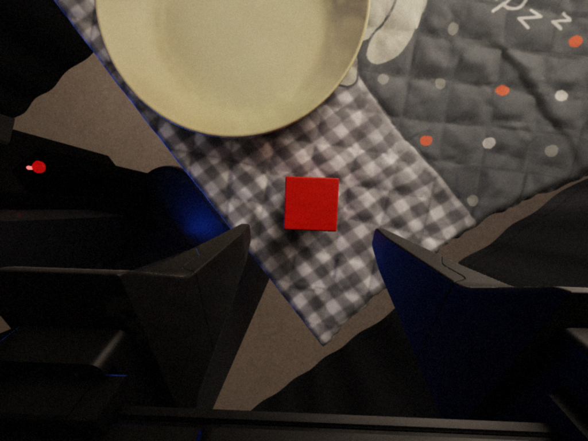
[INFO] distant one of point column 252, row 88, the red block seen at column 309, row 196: Point column 252, row 88
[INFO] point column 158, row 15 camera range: 0.174 metres
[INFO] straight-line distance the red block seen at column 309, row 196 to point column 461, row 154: 0.146 metres
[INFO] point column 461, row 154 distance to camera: 0.177 metres
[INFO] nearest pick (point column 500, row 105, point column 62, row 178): Point column 500, row 105
